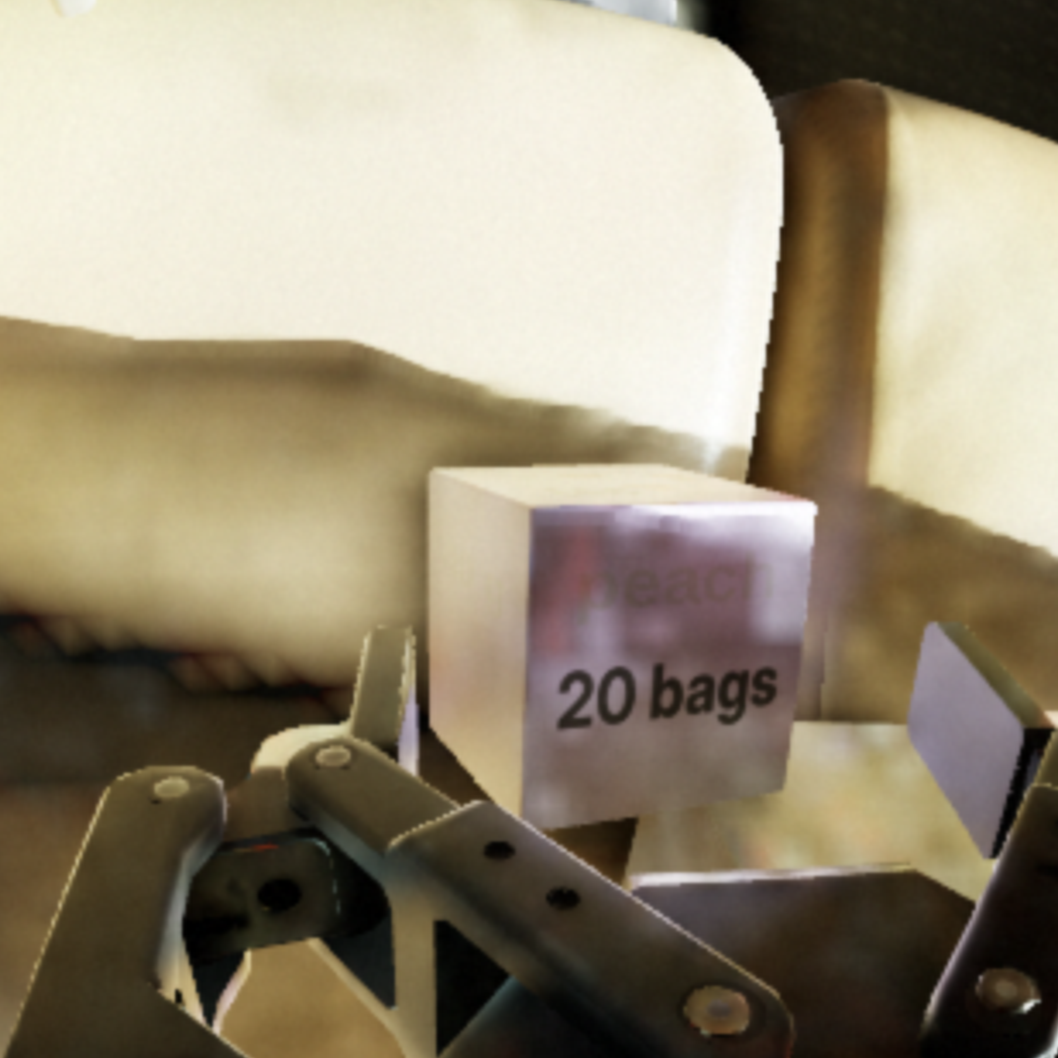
Q1. Measured side to side, is the small pink box at [592, 681] larger than 4.8 centimeters? Yes or no?
A1. Yes.

Q2. How far off is the small pink box at [592, 681] from whoever took this picture? [centimetres] Reply in plain English.
A2. The depth at the small pink box at [592, 681] is 16.4 centimeters.

